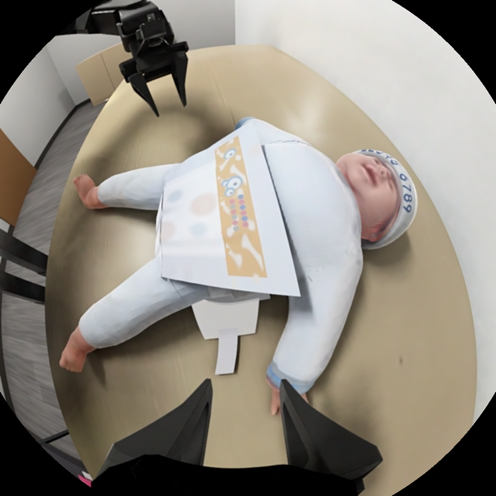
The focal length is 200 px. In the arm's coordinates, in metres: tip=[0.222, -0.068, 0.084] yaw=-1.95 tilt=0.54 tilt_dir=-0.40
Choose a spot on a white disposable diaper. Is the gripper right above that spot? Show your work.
White disposable diaper: pixel (240, 248)
Spot straight below the gripper: (245, 356)
Gap right in the picture: about -0.004 m
Gap up in the picture: about 0.096 m
Picture right, in the arm's axes = (cos(yaw), sin(yaw)) = (cos(-1.95), sin(-1.95)) = (-0.370, -0.929)
Picture up, in the arm's axes = (-sin(yaw), cos(yaw)) = (0.929, -0.370)
Move = gap right * picture right + gap up * picture up = -0.004 * (-0.370, -0.929) + 0.096 * (0.929, -0.370) = (0.091, -0.032) m
Goal = tip + move = (0.222, -0.068) + (0.091, -0.032) = (0.313, -0.100) m
Length of the move = sqrt(0.091^2 + (-0.032)^2) = 0.096 m
Lined up (within 0.02 m)? 0.096 >= 0.02, so no
